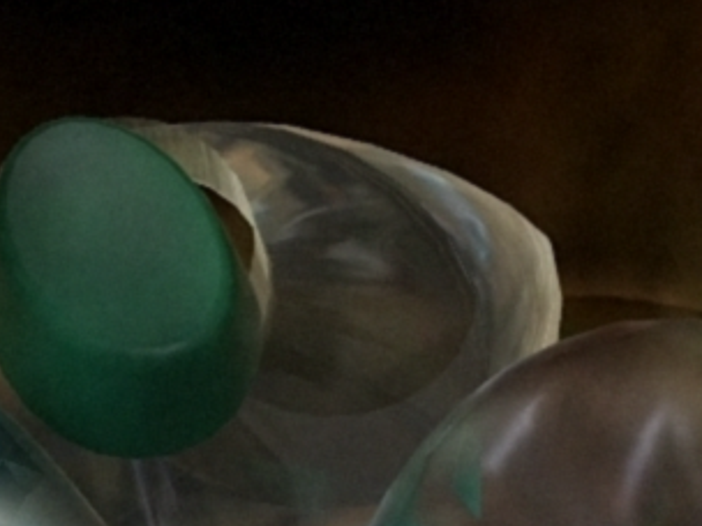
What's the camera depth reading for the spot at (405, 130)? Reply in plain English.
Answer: The spot at (405, 130) appears at a camera distance of 240 mm.
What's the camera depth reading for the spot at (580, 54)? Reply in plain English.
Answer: The spot at (580, 54) appears at a camera distance of 229 mm.
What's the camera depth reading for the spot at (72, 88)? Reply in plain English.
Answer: The spot at (72, 88) appears at a camera distance of 226 mm.
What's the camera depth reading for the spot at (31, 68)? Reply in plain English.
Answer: The spot at (31, 68) appears at a camera distance of 222 mm.
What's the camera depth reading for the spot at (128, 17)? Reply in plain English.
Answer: The spot at (128, 17) appears at a camera distance of 216 mm.
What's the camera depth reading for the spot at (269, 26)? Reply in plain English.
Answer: The spot at (269, 26) appears at a camera distance of 220 mm.
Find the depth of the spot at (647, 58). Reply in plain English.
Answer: The range from the camera to the spot at (647, 58) is 230 mm.
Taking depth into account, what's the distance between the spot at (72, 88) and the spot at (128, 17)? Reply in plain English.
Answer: The spot at (128, 17) lies at a distance from the spot at (72, 88) of about 14 mm.
